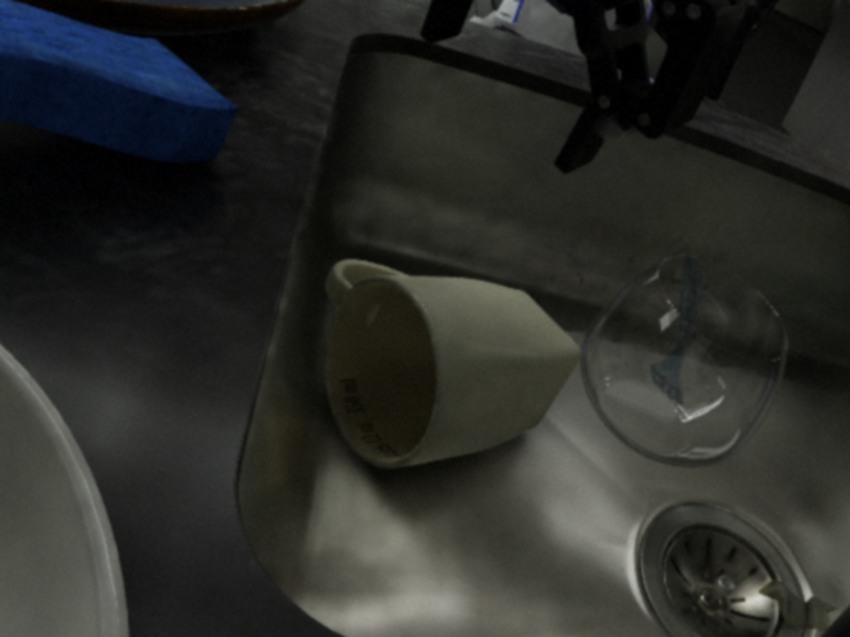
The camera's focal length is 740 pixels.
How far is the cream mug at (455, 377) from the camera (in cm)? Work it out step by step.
True size ≈ 12.4 cm
Endpoints: (324, 355), (557, 395)
Apparent size = sqrt((557 - 324)^2 + (395 - 355)^2) = 236 px
Distance from the camera = focal length * true size / apparent size = 740 * 12.4 / 236 = 38.9 cm
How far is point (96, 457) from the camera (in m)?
0.157
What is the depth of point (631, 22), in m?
0.273
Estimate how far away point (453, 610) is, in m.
0.300
